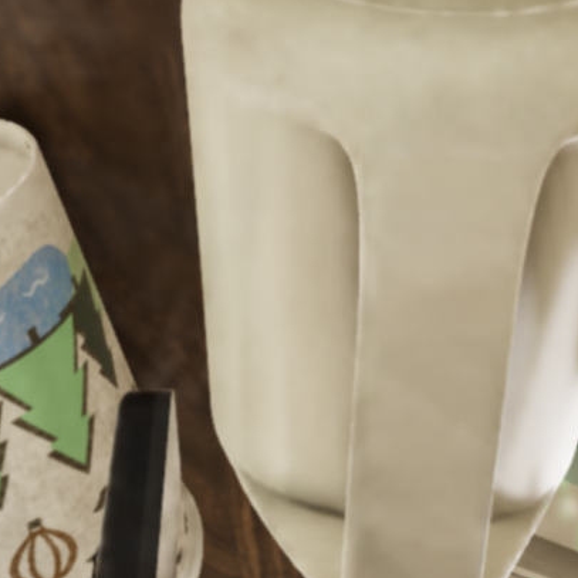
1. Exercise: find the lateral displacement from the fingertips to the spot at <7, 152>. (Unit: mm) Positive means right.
-70
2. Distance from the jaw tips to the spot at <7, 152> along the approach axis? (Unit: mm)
86
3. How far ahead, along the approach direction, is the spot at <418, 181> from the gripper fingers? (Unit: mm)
10
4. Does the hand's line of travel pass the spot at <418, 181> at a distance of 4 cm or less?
yes
